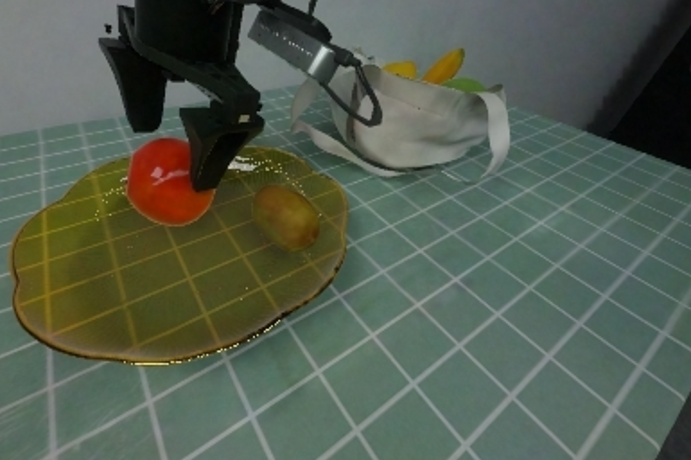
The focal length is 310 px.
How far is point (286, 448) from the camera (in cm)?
16.9
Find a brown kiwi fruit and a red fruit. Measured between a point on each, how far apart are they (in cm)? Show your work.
Brown kiwi fruit: pixel (282, 209), depth ≈ 24.2 cm
Red fruit: pixel (167, 166), depth ≈ 23.9 cm
Difference in the image plane ≈ 9.5 cm
Depth difference = 24.2 - 23.9 = 0.3 cm
Total distance = sqrt(difference in the image plane^2 + depth difference^2) = sqrt(9.5^2 + 0.3^2) = 9.5 cm
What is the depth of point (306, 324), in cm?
22.5
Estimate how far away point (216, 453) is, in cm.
16.5
